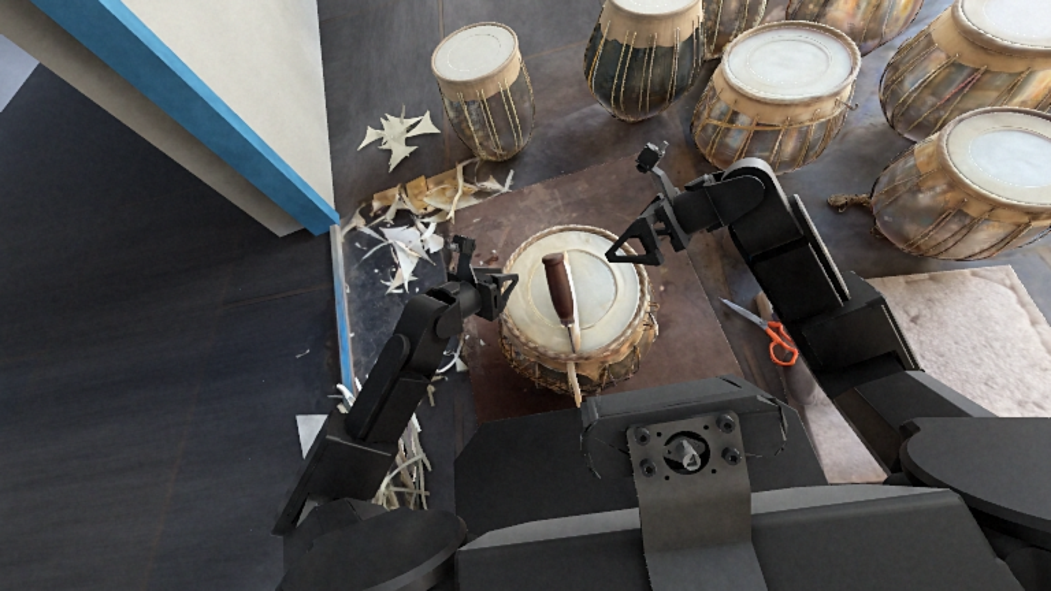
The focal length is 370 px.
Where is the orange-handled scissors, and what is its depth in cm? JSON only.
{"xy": [764, 323], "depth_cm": 86.6}
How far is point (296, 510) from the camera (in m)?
0.48
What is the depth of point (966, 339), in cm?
77.6
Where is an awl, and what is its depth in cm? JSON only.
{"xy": [561, 278], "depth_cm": 57.8}
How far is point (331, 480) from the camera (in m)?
0.49
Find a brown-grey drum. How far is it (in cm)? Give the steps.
Pixel: (991, 159)
Endpoints: (960, 114), (960, 261)
Span in the image = 261 - 114 = 147 px
Real span ~ 30.1 cm
Distance from the camera = focal length * real span / span in the image = 370 * 30.1 / 147 = 75.8 cm
